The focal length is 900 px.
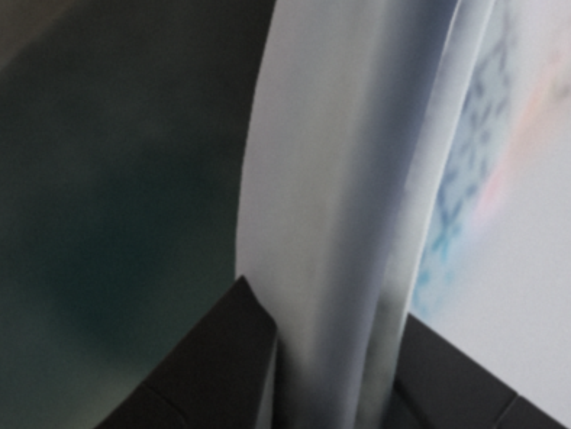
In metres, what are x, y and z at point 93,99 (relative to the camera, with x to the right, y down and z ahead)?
(-0.063, -0.038, 0.294)

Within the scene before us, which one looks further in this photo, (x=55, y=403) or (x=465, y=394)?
(x=55, y=403)

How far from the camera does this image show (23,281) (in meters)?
0.301

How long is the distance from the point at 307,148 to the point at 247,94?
10.17 inches

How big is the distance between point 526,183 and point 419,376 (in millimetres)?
176

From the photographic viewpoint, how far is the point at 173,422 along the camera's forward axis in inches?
2.77

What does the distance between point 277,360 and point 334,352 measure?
0.014 meters

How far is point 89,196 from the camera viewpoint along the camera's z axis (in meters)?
0.307

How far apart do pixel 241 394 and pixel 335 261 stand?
14 millimetres

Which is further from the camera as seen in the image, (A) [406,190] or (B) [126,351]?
(B) [126,351]

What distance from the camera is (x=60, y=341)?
0.321m

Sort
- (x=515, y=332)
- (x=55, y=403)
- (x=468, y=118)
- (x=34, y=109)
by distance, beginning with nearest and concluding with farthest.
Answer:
(x=468, y=118)
(x=515, y=332)
(x=34, y=109)
(x=55, y=403)

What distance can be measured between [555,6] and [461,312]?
0.081 meters

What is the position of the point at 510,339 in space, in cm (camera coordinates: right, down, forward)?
(6.1, 3.4, 24.6)

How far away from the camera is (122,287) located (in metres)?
0.333

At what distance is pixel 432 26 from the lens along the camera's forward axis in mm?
71

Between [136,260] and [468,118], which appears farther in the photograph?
[136,260]

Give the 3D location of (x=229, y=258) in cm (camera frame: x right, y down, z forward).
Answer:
(-2.3, 1.8, 36.8)

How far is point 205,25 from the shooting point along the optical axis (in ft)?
1.033

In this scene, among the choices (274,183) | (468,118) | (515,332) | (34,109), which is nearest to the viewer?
(274,183)

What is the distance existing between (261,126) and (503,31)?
0.125 m

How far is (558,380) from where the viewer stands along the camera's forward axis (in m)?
0.252

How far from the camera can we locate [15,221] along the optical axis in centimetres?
29.0
